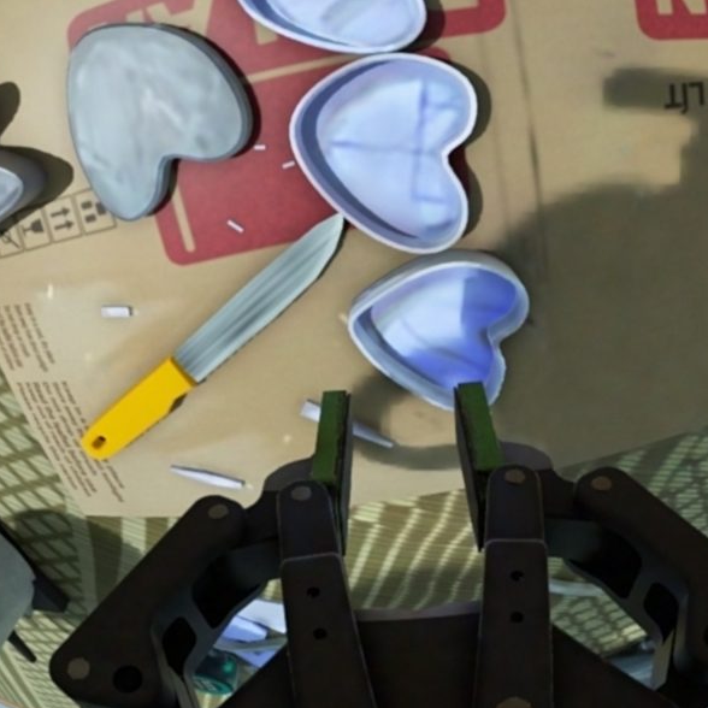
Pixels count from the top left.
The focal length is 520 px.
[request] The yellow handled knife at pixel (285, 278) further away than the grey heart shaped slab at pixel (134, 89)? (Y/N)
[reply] Y
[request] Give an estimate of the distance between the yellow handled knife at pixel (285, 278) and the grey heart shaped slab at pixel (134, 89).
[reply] 4.4 inches
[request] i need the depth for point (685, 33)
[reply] 6.9 inches
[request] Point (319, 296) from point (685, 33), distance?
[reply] 8.8 inches
